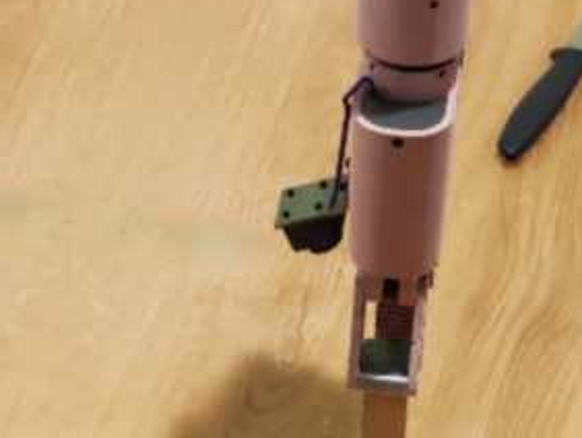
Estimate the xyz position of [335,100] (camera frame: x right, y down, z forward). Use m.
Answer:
(0.025, -0.067, 1.654)

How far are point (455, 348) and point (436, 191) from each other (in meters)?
0.257

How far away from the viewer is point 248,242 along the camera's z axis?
1.551 m

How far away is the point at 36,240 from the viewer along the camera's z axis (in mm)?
1549

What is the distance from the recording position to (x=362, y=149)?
1.230 meters

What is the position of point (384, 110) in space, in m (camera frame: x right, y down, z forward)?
(0.040, -0.046, 1.230)

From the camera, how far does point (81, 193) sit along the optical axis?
62.29 inches

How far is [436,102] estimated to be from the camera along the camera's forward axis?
1236 mm

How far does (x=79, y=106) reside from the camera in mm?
1645

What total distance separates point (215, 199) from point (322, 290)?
0.095 m

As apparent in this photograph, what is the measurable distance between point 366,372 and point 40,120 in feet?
1.309

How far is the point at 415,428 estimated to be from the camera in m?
1.438

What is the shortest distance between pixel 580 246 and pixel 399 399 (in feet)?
0.850

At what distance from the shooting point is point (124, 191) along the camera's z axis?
1584 mm
